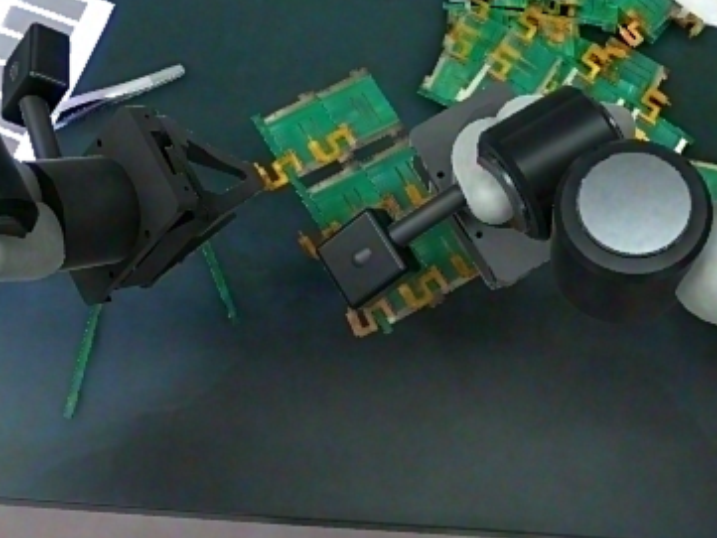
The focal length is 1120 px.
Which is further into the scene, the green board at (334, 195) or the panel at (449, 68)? the panel
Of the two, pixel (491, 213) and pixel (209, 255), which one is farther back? pixel (209, 255)
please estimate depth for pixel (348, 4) 849 mm
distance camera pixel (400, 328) 761 mm
